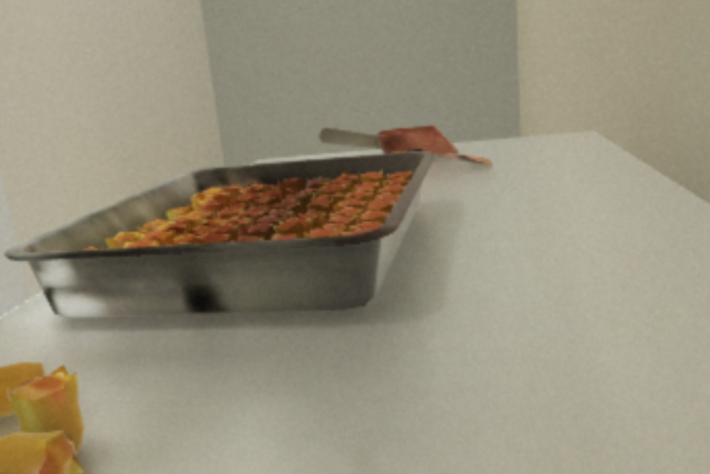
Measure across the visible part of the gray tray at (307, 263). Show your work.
Real size ≈ 27.5 cm
Edge pixels: (10, 258), (407, 228)
Apparent size = √((407 - 10)² + (258 - 228)²) = 398 px
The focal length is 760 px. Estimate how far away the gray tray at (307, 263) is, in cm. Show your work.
Distance = focal length × real size / apparent size = 760 × 27.5 / 398 = 52.5 cm
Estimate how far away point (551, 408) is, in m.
0.353
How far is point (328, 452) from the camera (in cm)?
33.6
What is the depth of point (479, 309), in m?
0.492
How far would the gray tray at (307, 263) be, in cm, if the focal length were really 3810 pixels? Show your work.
Distance = focal length × real size / apparent size = 3810 × 27.5 / 398 = 263.3 cm
